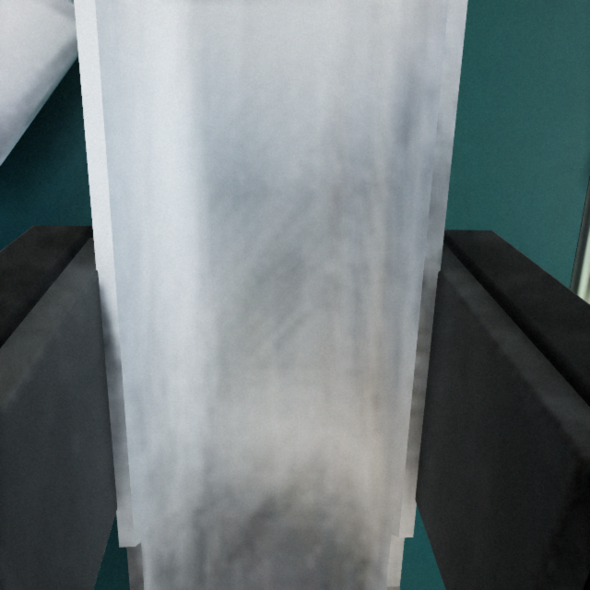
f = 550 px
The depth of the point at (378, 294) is 2.5in.
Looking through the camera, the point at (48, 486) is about 1.6in away.
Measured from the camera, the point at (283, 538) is 2.9in away.
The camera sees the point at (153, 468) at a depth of 2.6in.
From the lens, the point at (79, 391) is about 1.8in away.
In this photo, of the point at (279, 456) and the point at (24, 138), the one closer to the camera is the point at (279, 456).
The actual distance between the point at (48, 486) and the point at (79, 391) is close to 0.4in.
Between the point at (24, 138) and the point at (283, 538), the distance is 5.4in.
